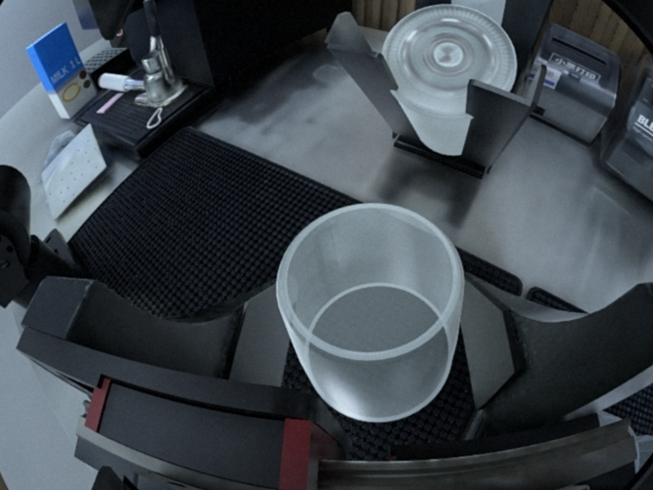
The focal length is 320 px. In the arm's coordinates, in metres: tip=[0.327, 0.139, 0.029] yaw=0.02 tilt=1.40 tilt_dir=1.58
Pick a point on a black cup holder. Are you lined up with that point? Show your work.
Black cup holder: at (527, 6)
Where the gripper would land if lowered vertically: (367, 332)
Gap right in the image ≈ 0.113 m
Gap up in the image ≈ 0.176 m
Image right, in the arm's axes = (cos(yaw), sin(yaw)) = (cos(0.02), sin(0.02)) = (1.000, 0.020)
Image up, in the arm's axes = (-sin(yaw), cos(yaw)) = (-0.020, 1.000)
Move = gap right * image right + gap up * image up = 0.113 * (1.000, 0.020) + 0.176 * (-0.020, 1.000) = (0.109, 0.178) m
Goal = tip + move = (0.327, 0.139) + (0.109, 0.178) = (0.436, 0.317) m
Length of the move = sqrt(0.109^2 + 0.178^2) = 0.209 m
Lined up (within 0.02 m)? 0.209 >= 0.02, so no
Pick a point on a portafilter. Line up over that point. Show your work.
Portafilter: at (150, 85)
Where the gripper would land if lowered vertically: (367, 332)
Gap right in the image ≈ -0.316 m
Gap up in the image ≈ 0.295 m
Image right, in the arm's axes = (cos(yaw), sin(yaw)) = (cos(0.02), sin(0.02)) = (1.000, 0.020)
Image up, in the arm's axes = (-sin(yaw), cos(yaw)) = (-0.020, 1.000)
Move = gap right * image right + gap up * image up = -0.316 * (1.000, 0.020) + 0.295 * (-0.020, 1.000) = (-0.322, 0.289) m
Goal = tip + move = (0.327, 0.139) + (-0.322, 0.289) = (0.005, 0.428) m
Length of the move = sqrt((-0.322)^2 + 0.289^2) = 0.433 m
Lined up to begin with (within 0.02 m)? 0.433 >= 0.02, so no
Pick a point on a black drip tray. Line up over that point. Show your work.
Black drip tray: at (131, 125)
Where the gripper would land if lowered vertically: (367, 332)
Gap right in the image ≈ -0.346 m
Gap up in the image ≈ 0.253 m
Image right, in the arm's axes = (cos(yaw), sin(yaw)) = (cos(0.02), sin(0.02)) = (1.000, 0.020)
Image up, in the arm's axes = (-sin(yaw), cos(yaw)) = (-0.020, 1.000)
Move = gap right * image right + gap up * image up = -0.346 * (1.000, 0.020) + 0.253 * (-0.020, 1.000) = (-0.351, 0.246) m
Goal = tip + move = (0.327, 0.139) + (-0.351, 0.246) = (-0.024, 0.385) m
Length of the move = sqrt((-0.351)^2 + 0.246^2) = 0.429 m
Lined up to begin with (within 0.02 m)? 0.429 >= 0.02, so no
